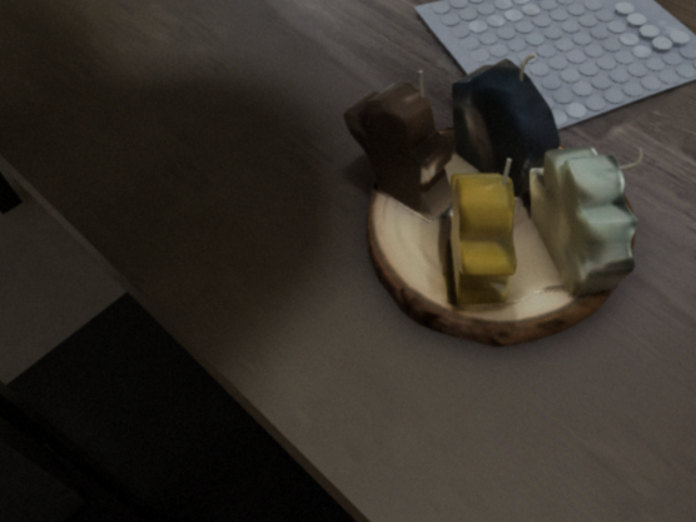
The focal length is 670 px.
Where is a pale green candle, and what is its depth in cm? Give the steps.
Pixel: (575, 233)
Edges: (583, 294), (586, 146)
Size in the image = sqrt((586 - 583)^2 + (294 - 146)^2) = 148 px
Real size ≈ 5.4 cm
Depth = focal length * real size / size in the image = 670 * 5.4 / 148 = 24.4 cm
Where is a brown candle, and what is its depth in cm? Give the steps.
Pixel: (416, 154)
Edges: (381, 92), (435, 216)
Size in the image = sqrt((435 - 381)^2 + (216 - 92)^2) = 135 px
Real size ≈ 5.5 cm
Depth = focal length * real size / size in the image = 670 * 5.5 / 135 = 27.3 cm
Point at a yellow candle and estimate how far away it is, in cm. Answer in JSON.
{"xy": [483, 204], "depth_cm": 22.0}
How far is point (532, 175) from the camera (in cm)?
26.3
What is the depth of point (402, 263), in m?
0.262
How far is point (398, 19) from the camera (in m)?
0.368
